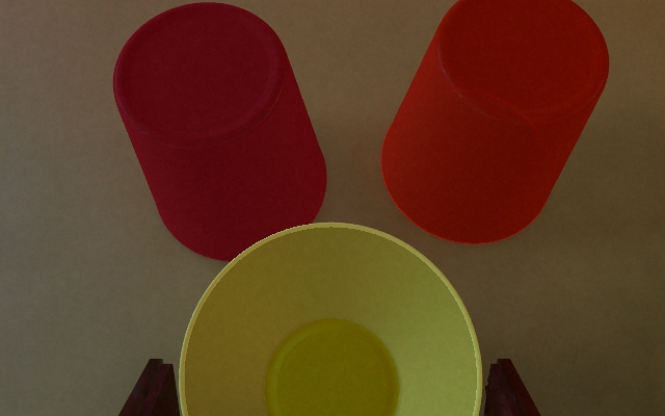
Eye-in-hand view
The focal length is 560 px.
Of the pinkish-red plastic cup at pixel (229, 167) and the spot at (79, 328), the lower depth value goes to the pinkish-red plastic cup at pixel (229, 167).
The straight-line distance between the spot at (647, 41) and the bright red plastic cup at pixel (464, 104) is 17 centimeters.
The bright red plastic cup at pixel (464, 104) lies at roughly 17 centimeters from the camera.
